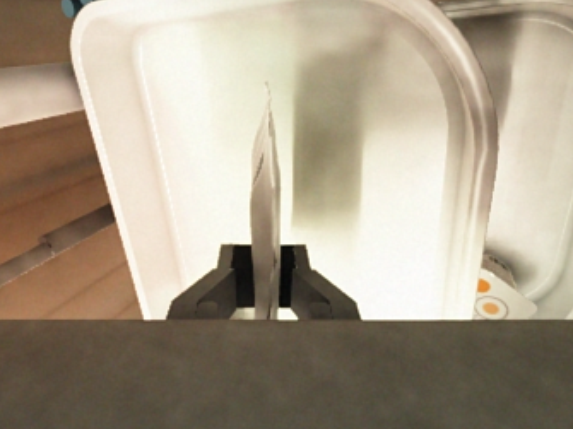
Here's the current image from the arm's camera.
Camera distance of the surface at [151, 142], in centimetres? 27.4 cm
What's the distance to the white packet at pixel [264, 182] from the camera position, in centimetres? 10.0 cm
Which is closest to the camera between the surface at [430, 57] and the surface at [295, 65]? the surface at [430, 57]
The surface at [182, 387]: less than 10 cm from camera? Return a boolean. true
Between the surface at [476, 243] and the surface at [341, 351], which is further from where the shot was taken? the surface at [476, 243]
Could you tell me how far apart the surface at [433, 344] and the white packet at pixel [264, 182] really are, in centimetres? 5.6 cm
